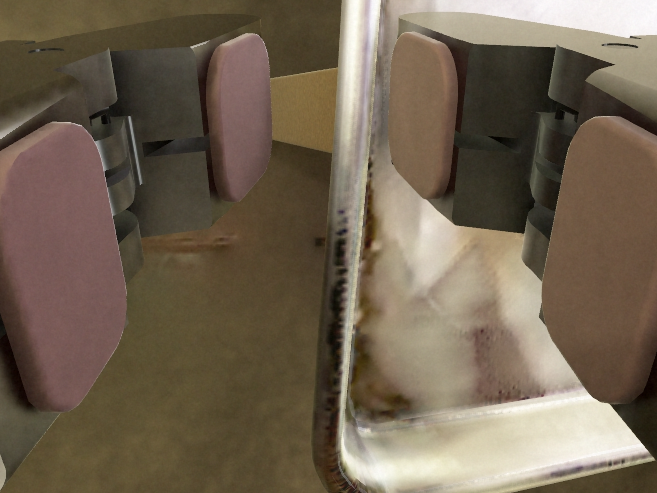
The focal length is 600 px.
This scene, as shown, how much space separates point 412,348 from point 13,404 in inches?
5.38

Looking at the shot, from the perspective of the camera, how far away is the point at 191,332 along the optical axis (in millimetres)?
1112

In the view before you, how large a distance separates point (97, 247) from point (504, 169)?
70mm

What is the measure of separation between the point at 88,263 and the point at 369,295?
0.368 feet

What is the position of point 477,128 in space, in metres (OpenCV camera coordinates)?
(0.026, -0.021, 0.106)

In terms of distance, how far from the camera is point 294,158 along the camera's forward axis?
1104 millimetres

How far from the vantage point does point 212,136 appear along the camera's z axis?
4.25 inches

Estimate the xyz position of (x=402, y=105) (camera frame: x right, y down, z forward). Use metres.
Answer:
(0.016, -0.030, 0.127)

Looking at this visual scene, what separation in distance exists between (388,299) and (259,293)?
978 mm

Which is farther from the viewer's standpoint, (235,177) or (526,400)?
(526,400)

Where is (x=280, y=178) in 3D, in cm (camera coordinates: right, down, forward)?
(-8.8, -12.4, 110.4)

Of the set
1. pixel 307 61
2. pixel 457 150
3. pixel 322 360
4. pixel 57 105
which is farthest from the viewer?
pixel 307 61

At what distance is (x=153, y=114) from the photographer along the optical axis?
102 mm

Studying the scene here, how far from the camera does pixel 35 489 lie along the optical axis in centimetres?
108.1

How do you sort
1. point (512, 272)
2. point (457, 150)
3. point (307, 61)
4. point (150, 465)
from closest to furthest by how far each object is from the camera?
1. point (457, 150)
2. point (512, 272)
3. point (307, 61)
4. point (150, 465)

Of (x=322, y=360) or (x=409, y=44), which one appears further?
(x=322, y=360)

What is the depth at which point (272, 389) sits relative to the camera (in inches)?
46.94

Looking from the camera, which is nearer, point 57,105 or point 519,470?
point 57,105

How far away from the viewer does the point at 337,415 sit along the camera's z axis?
0.151m

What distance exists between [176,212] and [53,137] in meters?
0.050

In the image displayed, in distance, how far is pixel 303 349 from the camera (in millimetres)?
1195

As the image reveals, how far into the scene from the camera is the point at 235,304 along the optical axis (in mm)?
1128

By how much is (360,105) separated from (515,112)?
0.040 meters
